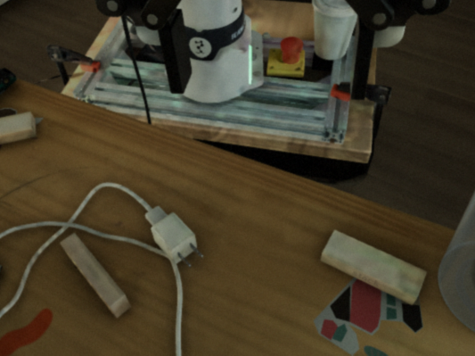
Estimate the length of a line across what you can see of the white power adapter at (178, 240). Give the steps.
Real size ≈ 2.9 cm
Edges: (165, 252), (191, 230)
Size in the image = √((191 − 165)² + (252 − 230)²) = 34 px
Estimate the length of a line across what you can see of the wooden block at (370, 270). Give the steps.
Real size ≈ 2.8 cm
Edges: (365, 282), (381, 250)
Size in the image = √((381 − 365)² + (282 − 250)²) = 36 px
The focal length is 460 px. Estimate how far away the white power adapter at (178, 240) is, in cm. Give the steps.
Distance = focal length × real size ÷ size in the image = 460 × 2.9 ÷ 34 = 39.2 cm
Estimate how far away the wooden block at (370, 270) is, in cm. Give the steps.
Distance = focal length × real size ÷ size in the image = 460 × 2.8 ÷ 36 = 35.8 cm
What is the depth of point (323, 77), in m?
0.906
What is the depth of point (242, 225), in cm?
40.4
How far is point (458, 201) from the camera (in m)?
1.522
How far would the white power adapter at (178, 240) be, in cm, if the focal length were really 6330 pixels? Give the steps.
Distance = focal length × real size ÷ size in the image = 6330 × 2.9 ÷ 34 = 539.9 cm
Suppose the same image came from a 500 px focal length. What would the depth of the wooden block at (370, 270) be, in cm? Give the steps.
Distance = focal length × real size ÷ size in the image = 500 × 2.8 ÷ 36 = 38.9 cm
